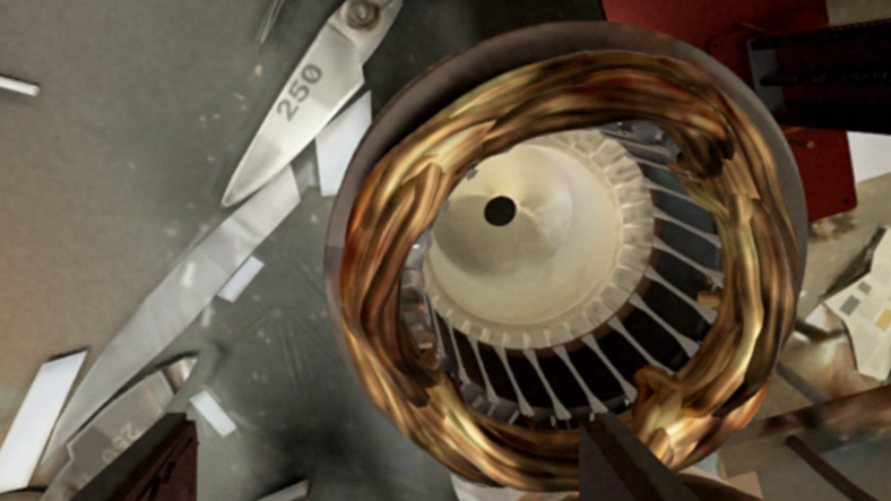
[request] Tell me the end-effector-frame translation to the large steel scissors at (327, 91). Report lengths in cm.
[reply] left by 3.8; up by 9.5; forward by 17.5
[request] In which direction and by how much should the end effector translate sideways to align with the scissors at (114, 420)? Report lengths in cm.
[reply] left by 16.6
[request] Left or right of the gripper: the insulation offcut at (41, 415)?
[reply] left
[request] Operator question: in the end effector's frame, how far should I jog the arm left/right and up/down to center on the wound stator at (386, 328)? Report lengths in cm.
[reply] left by 0.2; up by 1.6
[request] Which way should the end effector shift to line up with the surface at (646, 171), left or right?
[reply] right
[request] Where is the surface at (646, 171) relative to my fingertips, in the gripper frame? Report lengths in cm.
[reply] right by 8.0; up by 5.3; forward by 7.8
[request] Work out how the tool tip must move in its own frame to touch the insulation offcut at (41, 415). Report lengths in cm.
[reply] left by 21.3; down by 8.9; forward by 21.4
